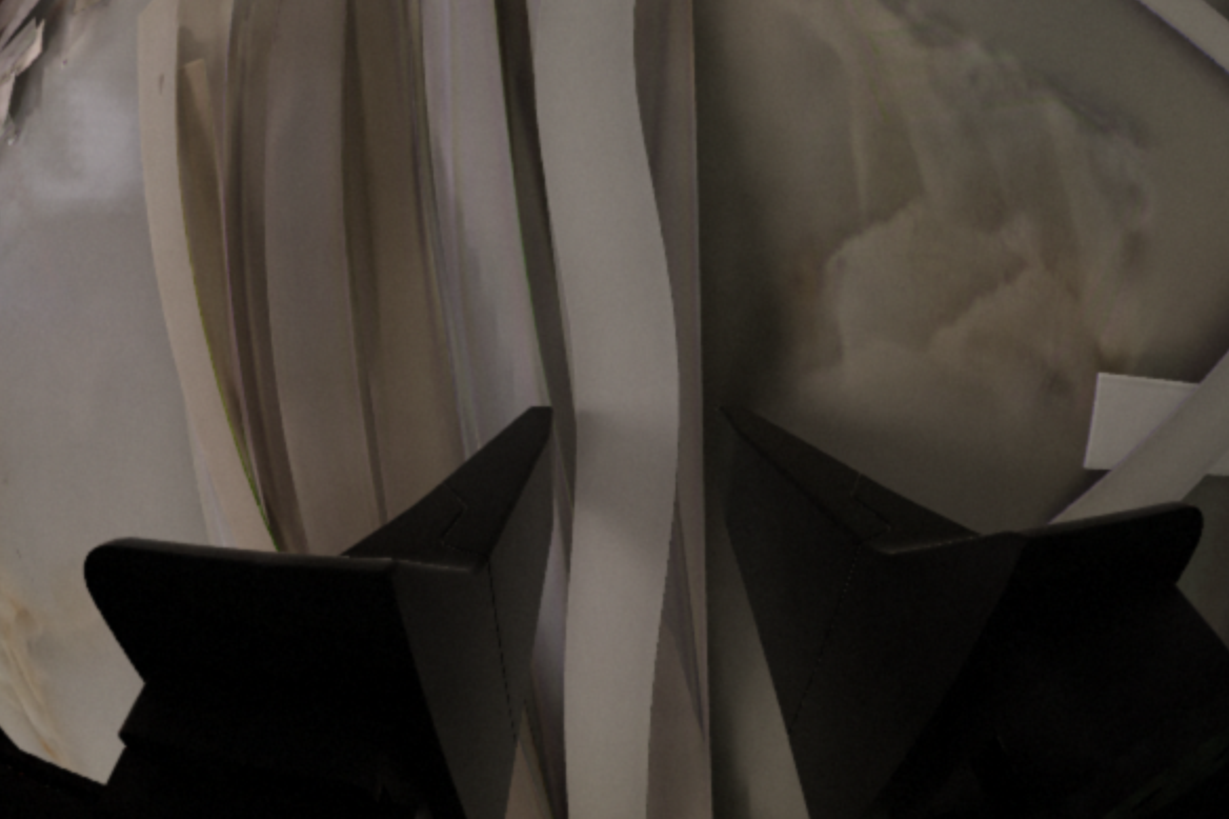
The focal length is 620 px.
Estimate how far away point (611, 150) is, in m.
0.103
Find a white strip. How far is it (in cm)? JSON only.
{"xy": [607, 811], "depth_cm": 11.2}
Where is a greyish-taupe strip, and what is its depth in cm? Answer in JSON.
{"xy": [293, 196], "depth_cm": 11.3}
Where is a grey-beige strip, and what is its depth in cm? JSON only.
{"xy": [394, 190], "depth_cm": 11.5}
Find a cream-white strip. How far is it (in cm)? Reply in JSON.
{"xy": [192, 337], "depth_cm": 11.4}
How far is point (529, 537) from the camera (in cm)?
8.1
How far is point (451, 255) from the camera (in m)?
0.118
